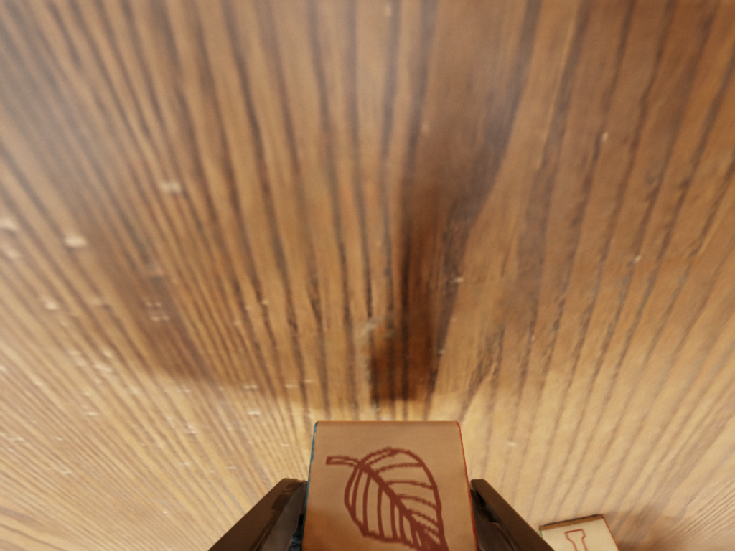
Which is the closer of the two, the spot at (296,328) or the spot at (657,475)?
the spot at (296,328)
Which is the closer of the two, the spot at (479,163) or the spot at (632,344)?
the spot at (479,163)
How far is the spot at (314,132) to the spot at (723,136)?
0.070 m
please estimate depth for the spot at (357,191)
0.072 m
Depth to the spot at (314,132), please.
0.064 m
